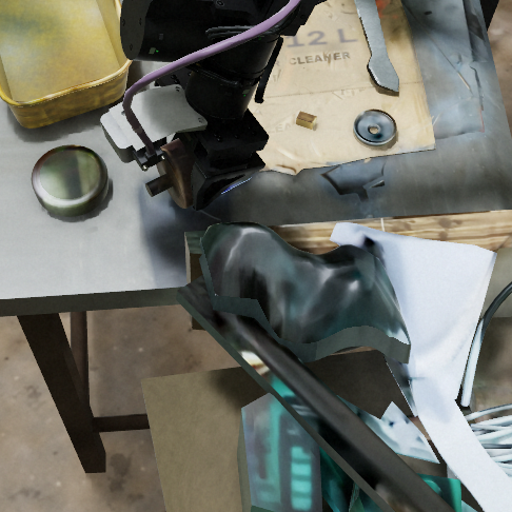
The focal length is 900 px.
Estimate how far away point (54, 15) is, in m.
1.02
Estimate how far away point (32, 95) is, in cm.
97.3
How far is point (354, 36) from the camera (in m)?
1.01
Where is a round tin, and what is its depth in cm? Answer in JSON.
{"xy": [72, 178], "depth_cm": 90.6}
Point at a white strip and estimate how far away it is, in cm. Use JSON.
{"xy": [460, 446], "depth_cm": 77.1}
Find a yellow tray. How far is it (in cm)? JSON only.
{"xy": [72, 72], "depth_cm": 98.7}
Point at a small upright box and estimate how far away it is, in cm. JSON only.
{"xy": [282, 446], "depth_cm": 72.0}
